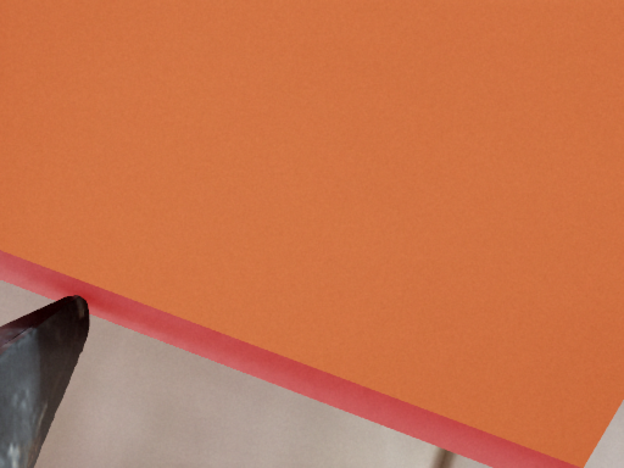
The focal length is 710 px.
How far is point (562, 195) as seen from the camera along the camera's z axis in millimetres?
105

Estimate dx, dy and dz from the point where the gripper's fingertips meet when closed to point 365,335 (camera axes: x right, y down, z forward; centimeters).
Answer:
(-0.2, 0.7, -3.9)

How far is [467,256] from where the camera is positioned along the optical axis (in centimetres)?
10.3

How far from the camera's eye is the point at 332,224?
10.5 cm

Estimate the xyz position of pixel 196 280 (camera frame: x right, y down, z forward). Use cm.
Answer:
(-1.7, 0.7, 10.3)

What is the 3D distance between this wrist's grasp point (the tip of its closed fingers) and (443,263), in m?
0.038

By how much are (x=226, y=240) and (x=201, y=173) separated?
1.2cm

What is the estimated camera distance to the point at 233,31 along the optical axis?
0.383 feet

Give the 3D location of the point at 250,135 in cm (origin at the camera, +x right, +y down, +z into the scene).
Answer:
(-1.0, -1.5, 11.0)

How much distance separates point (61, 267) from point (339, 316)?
0.136 feet

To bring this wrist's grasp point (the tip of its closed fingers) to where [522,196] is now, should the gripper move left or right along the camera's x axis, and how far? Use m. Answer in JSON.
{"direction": "right", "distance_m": 0.022}

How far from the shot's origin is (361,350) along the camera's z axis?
99 millimetres

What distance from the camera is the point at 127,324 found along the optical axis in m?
0.141

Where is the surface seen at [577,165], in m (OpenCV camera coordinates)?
(0.040, -0.010, 0.107)

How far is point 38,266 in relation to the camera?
0.350 feet

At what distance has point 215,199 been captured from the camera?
10.7cm

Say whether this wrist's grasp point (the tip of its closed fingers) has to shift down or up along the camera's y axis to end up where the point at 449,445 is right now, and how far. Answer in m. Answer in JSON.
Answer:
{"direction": "down", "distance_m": 0.031}

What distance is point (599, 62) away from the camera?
4.43 inches

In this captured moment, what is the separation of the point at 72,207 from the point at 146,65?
0.027 m

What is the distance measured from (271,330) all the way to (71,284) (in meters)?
0.035
